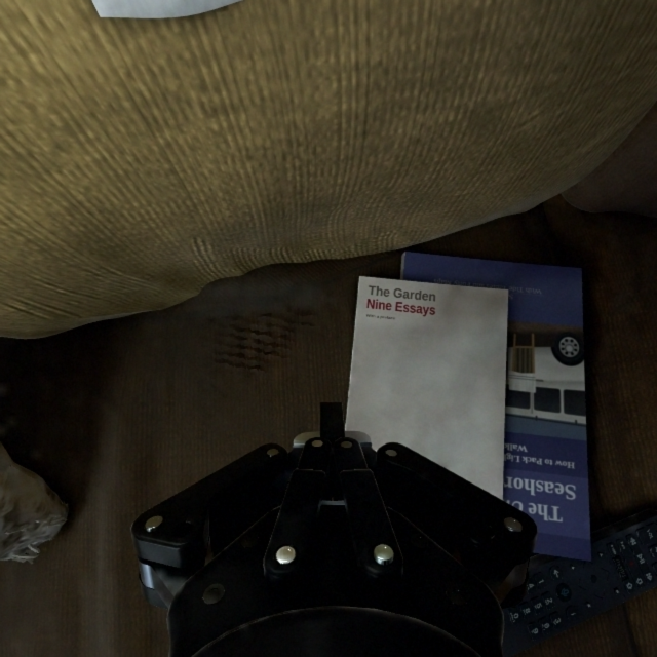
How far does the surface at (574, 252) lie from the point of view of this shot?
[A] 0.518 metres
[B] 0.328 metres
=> B
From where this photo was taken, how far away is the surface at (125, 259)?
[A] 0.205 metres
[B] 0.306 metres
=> A
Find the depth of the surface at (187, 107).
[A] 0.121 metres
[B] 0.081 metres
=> A
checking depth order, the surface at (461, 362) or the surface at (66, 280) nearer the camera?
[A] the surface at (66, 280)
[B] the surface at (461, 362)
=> A
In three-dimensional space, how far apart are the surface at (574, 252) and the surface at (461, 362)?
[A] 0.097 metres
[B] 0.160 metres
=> B
